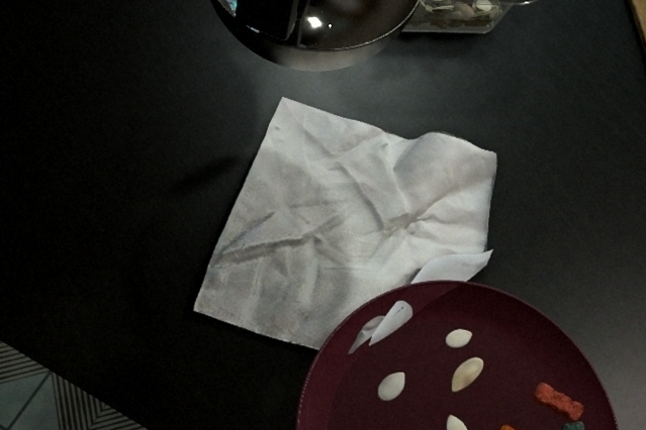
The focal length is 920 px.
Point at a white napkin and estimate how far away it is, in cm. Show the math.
Location: (403, 211)
Endpoints: (239, 193), (473, 275)
Size in pixels = sqrt((473 - 239)**2 + (275 - 193)**2) = 248 px
True size ~ 15.5 cm
Depth = focal length * true size / size in pixels = 920 * 15.5 / 248 = 57.5 cm
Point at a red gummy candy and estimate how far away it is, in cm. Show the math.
Location: (574, 408)
Endpoints: (535, 390), (581, 414)
Size in pixels = sqrt((581 - 535)**2 + (414 - 390)**2) = 52 px
True size ~ 3.0 cm
Depth = focal length * true size / size in pixels = 920 * 3.0 / 52 = 53.1 cm
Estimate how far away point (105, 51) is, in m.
0.620
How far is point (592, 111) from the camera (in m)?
0.674
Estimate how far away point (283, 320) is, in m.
0.541
